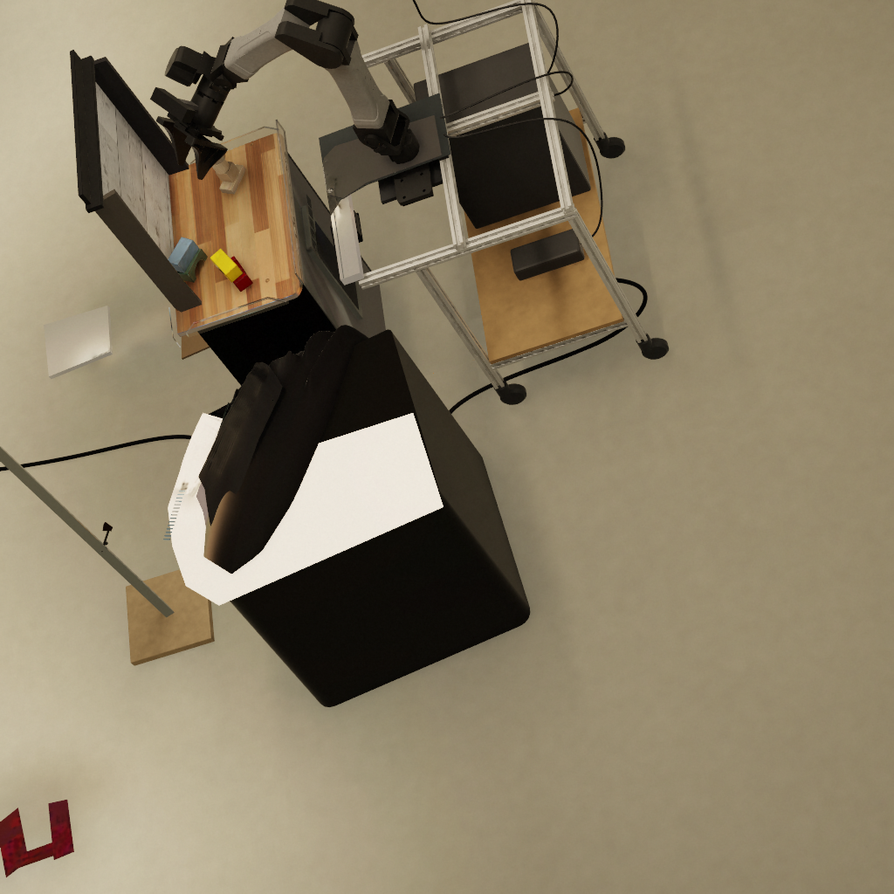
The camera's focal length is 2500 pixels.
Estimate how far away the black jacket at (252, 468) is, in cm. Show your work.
True size ≈ 47.0 cm
Endpoints: (210, 560), (316, 332)
Apparent size = √((316 − 210)² + (560 − 332)²) = 251 px
Depth = focal length × true size ÷ apparent size = 2500 × 47.0 ÷ 251 = 468.1 cm
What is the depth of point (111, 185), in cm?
459.0
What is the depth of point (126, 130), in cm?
476.2
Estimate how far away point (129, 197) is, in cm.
466.7
